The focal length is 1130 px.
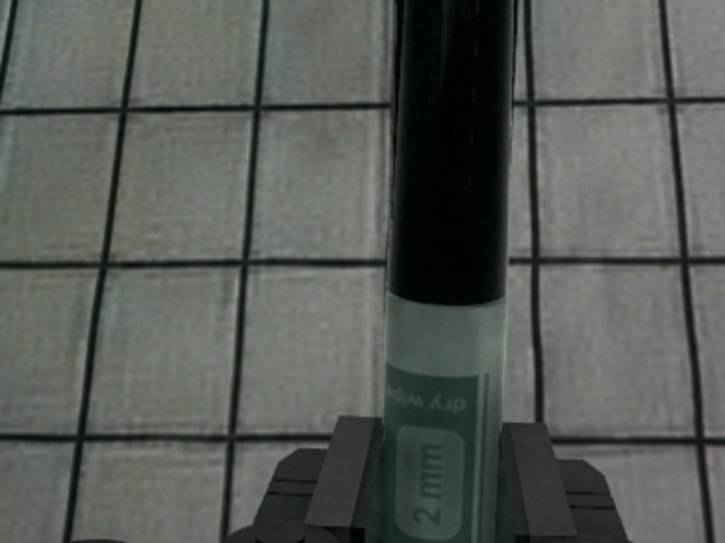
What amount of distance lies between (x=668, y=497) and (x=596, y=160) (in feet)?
0.293

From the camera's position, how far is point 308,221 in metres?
0.298

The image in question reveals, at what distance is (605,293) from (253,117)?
0.107 m

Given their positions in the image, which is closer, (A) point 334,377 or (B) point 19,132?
(A) point 334,377

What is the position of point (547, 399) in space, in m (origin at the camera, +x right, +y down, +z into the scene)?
(0.045, 0.031, 0.273)

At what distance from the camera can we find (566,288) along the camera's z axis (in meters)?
0.283

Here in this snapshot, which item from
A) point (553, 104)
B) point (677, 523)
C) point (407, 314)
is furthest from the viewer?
point (553, 104)

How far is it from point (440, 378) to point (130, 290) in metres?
0.169

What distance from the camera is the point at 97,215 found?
0.304 meters

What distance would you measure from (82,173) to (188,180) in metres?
0.030

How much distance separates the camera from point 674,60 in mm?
305

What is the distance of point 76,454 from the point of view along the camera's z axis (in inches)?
11.04

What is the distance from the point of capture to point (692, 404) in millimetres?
269

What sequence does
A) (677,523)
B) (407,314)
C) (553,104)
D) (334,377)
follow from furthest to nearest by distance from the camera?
1. (553,104)
2. (334,377)
3. (677,523)
4. (407,314)

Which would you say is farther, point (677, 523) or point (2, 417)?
point (2, 417)

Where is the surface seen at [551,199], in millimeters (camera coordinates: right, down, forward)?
(49, -19, 293)

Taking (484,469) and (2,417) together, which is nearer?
(484,469)

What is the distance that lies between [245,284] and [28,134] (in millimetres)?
79

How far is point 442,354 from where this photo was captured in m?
0.141

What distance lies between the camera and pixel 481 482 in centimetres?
14.7

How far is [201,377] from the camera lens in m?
0.285

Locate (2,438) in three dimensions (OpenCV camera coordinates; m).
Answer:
(-0.089, 0.041, 0.284)

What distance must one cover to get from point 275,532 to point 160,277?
18.8 cm
